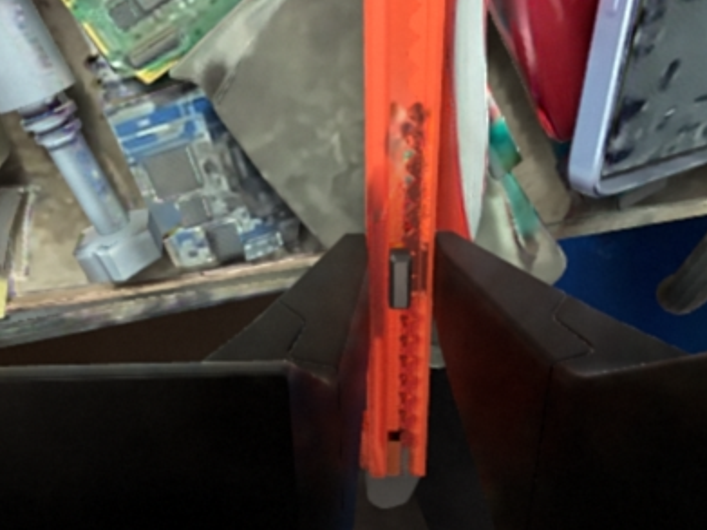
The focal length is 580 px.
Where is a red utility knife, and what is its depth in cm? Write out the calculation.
Position in the image: (402, 35)
Opposite edges: (365, 62), (442, 62)
Span in pixels = 442 - 365 = 77 px
Actual span ≈ 1.2 cm
Depth = focal length × actual span / span in pixels = 580 × 1.2 / 77 = 9.0 cm
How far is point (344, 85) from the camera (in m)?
0.12
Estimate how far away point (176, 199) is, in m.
0.14
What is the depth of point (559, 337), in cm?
6.3
